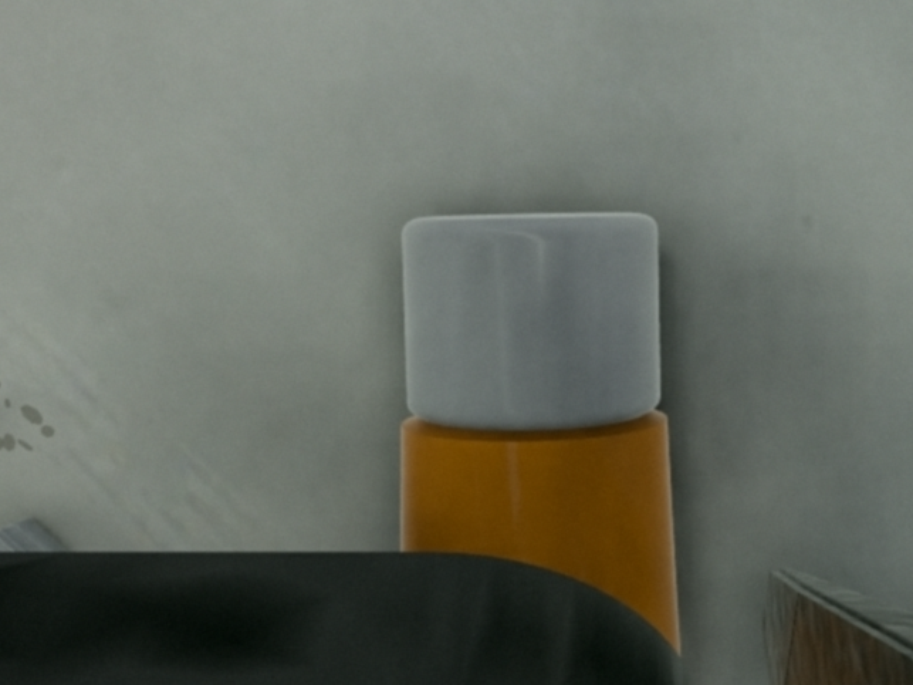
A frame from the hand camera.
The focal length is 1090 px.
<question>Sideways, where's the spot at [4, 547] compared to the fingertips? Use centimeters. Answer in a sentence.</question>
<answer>The TCP must translate sideways to align with the spot at [4, 547], by 7 centimeters to the left.</answer>
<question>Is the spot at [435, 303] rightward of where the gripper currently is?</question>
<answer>nope</answer>
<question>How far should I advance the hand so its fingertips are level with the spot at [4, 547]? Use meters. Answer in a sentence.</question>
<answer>Projected onto the approach axis, the distance from the fingertips to the spot at [4, 547] comes to 0.01 meters.</answer>
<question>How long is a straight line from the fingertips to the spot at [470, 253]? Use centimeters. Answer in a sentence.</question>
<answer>The Euclidean distance from the gripper fingertips to the spot at [470, 253] is 4 centimeters.</answer>
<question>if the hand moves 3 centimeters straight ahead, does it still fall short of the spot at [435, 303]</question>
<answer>nope</answer>
